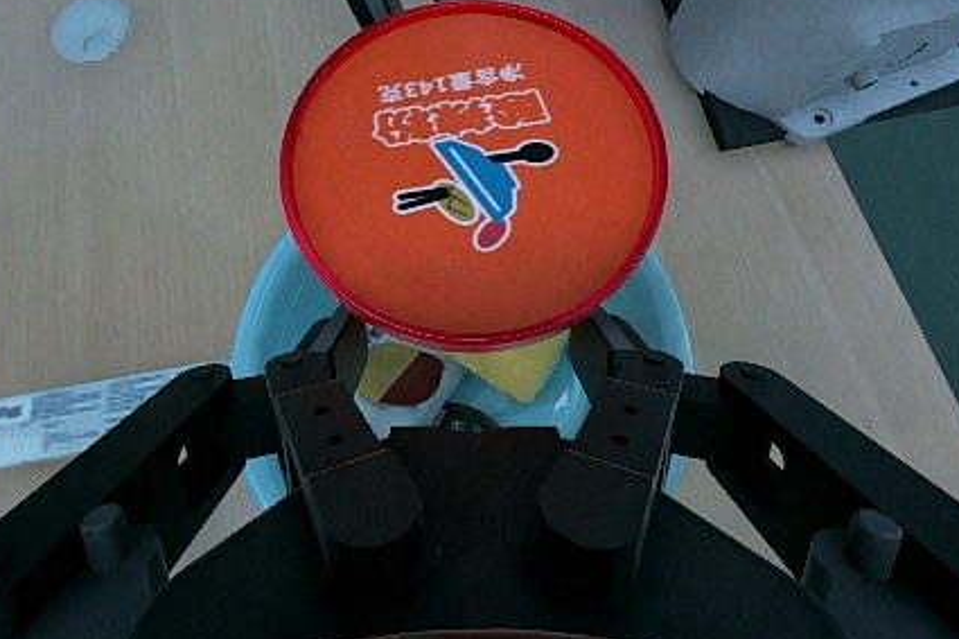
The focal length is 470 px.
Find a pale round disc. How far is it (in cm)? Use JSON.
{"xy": [89, 25], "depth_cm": 42.6}
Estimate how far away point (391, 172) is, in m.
0.14
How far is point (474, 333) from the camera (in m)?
0.12
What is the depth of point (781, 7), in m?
0.30
